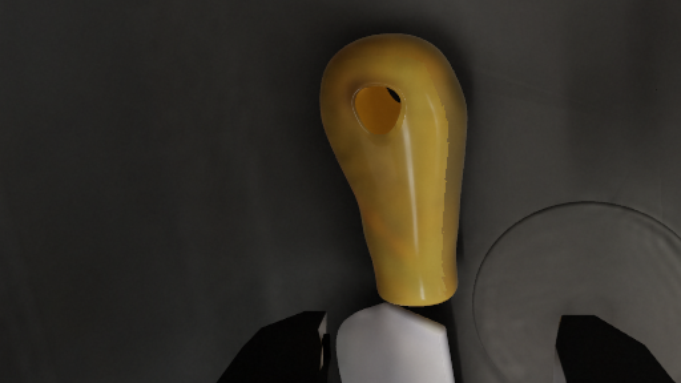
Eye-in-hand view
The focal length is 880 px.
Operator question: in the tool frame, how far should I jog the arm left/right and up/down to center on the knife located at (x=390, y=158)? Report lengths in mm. left: 9 and up: 24
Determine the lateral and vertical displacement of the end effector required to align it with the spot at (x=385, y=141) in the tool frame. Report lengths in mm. left: 10 and up: 28
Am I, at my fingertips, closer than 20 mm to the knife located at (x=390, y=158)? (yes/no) no
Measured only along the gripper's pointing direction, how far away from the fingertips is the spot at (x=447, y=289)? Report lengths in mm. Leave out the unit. 40
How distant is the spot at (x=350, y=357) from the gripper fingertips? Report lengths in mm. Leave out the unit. 59
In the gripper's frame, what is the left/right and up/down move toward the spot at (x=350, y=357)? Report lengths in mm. left: 19 and down: 26
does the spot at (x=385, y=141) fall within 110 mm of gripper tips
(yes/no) yes
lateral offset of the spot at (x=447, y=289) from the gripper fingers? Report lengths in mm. right: 2
